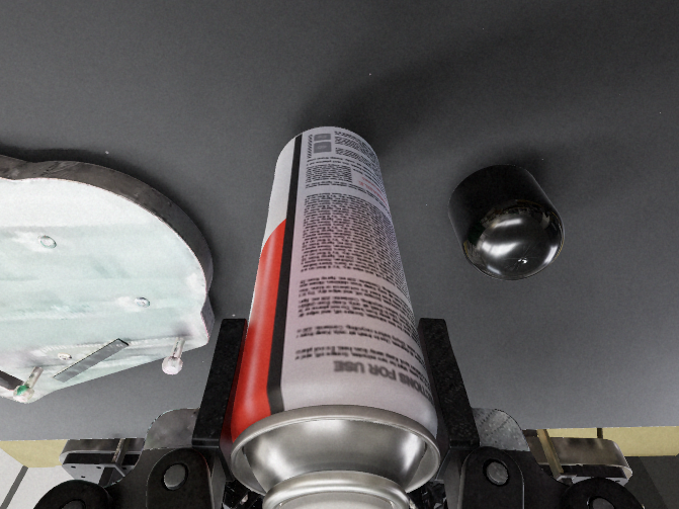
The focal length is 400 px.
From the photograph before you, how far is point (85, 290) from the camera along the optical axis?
10.51 inches

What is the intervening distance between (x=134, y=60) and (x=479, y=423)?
0.209 metres

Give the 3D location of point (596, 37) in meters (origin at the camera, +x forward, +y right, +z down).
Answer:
(0.187, 0.119, -0.101)

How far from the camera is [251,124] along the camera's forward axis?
212 mm

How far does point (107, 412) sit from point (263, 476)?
414mm

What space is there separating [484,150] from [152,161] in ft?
0.616

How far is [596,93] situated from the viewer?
0.205 metres

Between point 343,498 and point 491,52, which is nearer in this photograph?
point 343,498

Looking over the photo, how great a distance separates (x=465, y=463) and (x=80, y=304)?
0.919 feet

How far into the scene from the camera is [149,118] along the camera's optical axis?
0.684ft

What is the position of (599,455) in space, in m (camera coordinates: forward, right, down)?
(0.492, 0.304, 0.235)

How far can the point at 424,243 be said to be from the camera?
0.270 meters

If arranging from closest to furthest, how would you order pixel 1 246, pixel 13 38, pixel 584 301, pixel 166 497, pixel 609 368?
pixel 166 497 < pixel 13 38 < pixel 1 246 < pixel 584 301 < pixel 609 368

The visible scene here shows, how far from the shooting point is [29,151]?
220 mm

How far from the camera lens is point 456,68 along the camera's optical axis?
0.195 meters

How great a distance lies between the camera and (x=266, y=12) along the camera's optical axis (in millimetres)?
177

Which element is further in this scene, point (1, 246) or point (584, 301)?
point (584, 301)
